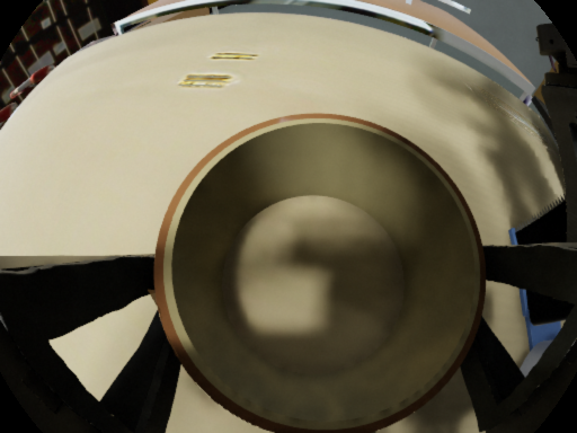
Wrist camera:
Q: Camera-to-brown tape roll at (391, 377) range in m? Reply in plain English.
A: I'd say 0.05 m.
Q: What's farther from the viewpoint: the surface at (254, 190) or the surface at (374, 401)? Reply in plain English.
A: The surface at (254, 190) is the more distant one.
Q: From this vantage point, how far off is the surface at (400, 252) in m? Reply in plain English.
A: Close to 0.09 m.
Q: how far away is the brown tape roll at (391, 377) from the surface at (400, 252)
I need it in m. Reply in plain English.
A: It's about 0.05 m.
